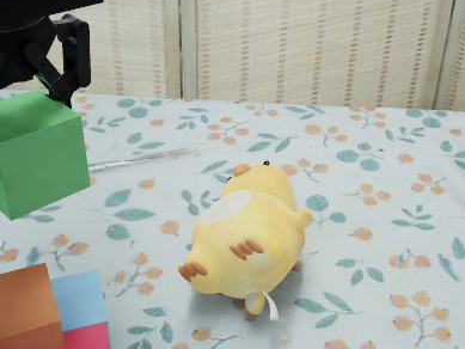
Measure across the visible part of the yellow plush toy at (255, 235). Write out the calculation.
Real span ~ 11.2 cm
Edge pixels: (202, 213), (299, 253)
Apparent span = sqrt((299 - 202)**2 + (253 - 213)**2) = 105 px
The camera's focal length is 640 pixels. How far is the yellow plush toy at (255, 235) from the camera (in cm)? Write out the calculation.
Depth = focal length * real span / apparent span = 640 * 11.2 / 105 = 68.3 cm
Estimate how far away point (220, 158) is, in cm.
94.1
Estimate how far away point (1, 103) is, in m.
0.538
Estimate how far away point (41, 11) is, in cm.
42.7
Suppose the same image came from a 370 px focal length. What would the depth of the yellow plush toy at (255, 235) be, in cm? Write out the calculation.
Depth = focal length * real span / apparent span = 370 * 11.2 / 105 = 39.5 cm
